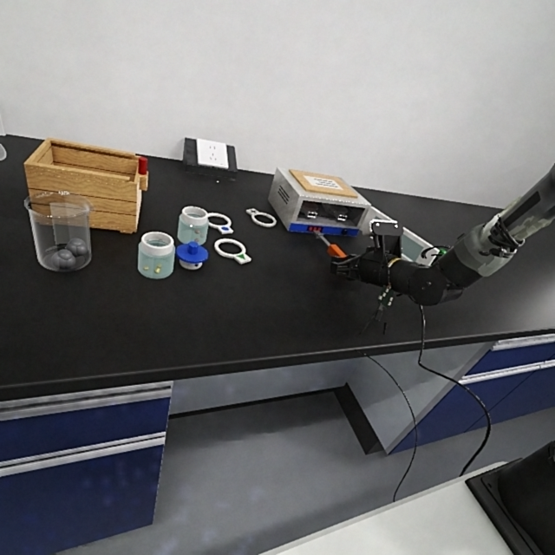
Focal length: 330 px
- measured distance the transparent glass beaker at (52, 224) to the board at (325, 186) (inches): 22.7
- distance camera to the transparent glass beaker at (52, 224) (inches): 16.9
- depth to the board at (325, 186) (inches): 31.6
